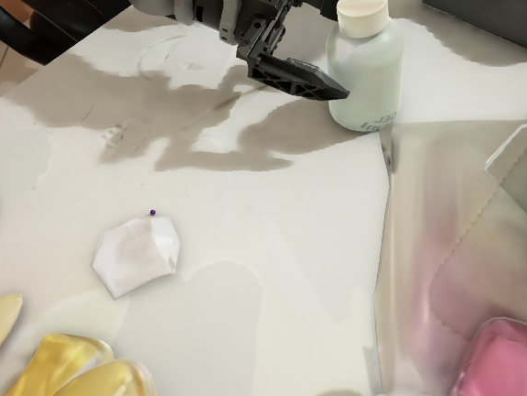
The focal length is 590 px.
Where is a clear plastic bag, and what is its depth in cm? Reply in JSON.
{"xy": [473, 256], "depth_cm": 41.3}
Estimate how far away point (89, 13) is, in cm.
93.5
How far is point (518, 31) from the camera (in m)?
0.52
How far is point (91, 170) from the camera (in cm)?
53.2
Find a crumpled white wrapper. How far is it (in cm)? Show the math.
Pixel: (122, 256)
Edges: (95, 272), (176, 234)
Size in the image = sqrt((176 - 95)**2 + (272 - 234)**2) = 89 px
Real size ~ 6.9 cm
Depth = focal length * real size / size in the image = 590 * 6.9 / 89 = 45.7 cm
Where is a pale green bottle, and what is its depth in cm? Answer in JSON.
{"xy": [357, 71], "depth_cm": 44.9}
